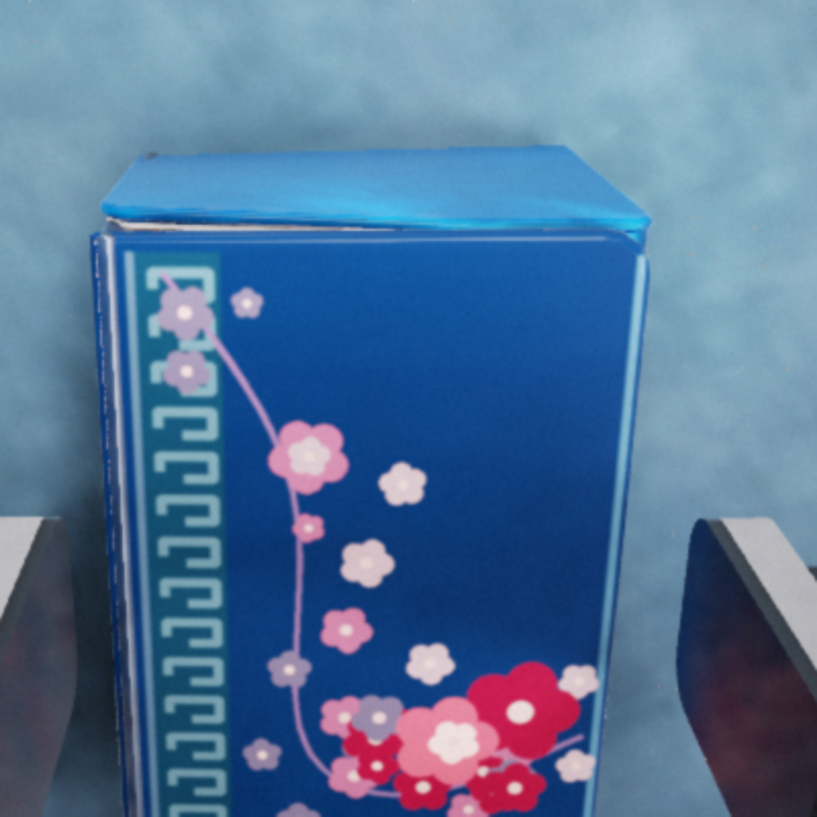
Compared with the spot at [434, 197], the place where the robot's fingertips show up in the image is lower.
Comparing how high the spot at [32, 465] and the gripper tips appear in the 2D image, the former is higher.
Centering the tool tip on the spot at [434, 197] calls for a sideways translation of 0.006 metres right.
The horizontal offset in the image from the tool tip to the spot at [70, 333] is 0.038 metres left.
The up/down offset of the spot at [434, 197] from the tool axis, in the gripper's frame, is 0.039 metres up.
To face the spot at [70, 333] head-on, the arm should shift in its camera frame up.
